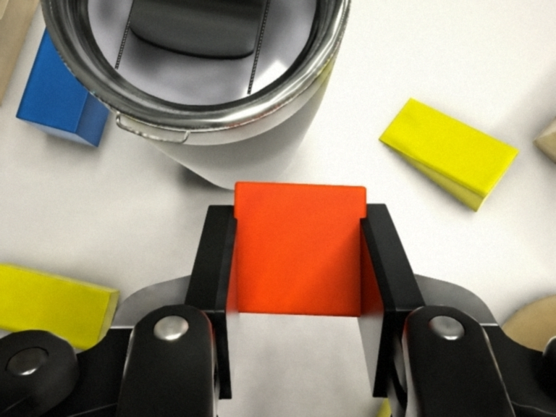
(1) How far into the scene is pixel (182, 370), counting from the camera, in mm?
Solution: 63
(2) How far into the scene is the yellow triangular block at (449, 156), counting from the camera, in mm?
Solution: 236
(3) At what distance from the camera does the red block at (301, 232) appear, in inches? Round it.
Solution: 4
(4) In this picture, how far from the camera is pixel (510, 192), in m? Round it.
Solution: 0.25
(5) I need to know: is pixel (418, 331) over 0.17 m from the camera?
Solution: Nope
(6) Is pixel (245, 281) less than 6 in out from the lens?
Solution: Yep
